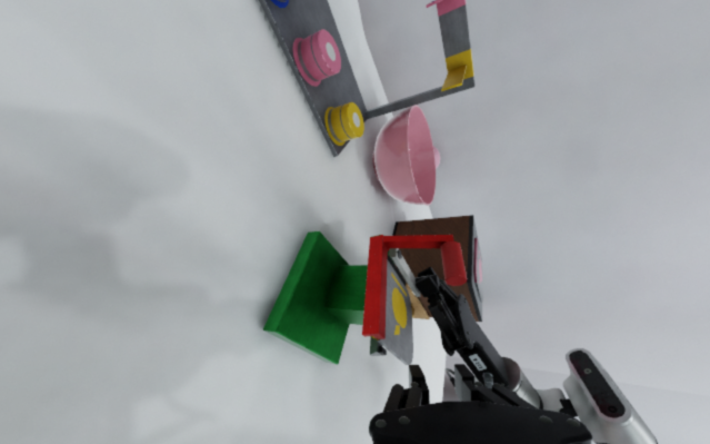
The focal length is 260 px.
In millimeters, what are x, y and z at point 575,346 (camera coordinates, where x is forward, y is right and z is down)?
(1047, 955, 539)

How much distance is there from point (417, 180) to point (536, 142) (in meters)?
0.247

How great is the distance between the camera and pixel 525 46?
39.6cm

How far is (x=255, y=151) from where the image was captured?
227mm

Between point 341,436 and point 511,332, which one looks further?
point 511,332

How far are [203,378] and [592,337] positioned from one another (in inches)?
52.98

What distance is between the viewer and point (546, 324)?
38.49 inches

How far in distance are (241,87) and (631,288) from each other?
1.049m

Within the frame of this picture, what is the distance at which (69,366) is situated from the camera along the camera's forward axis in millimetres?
125

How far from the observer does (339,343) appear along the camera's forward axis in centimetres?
27.1

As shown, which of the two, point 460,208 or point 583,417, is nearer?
point 583,417

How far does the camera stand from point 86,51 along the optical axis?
5.71 inches

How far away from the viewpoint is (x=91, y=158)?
0.141 meters

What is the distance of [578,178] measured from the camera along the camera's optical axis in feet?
1.690

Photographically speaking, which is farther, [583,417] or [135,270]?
[583,417]

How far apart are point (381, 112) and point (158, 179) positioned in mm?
296

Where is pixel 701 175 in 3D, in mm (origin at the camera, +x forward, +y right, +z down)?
(441, 625, -83)

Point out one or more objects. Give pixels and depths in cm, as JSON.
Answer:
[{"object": "rack", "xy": [450, 5], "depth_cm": 28.2}, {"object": "pink bowl", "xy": [406, 165], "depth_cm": 34.8}, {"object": "yellow tin", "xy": [345, 117], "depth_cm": 29.5}, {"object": "pink tin", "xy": [327, 60], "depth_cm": 26.8}]
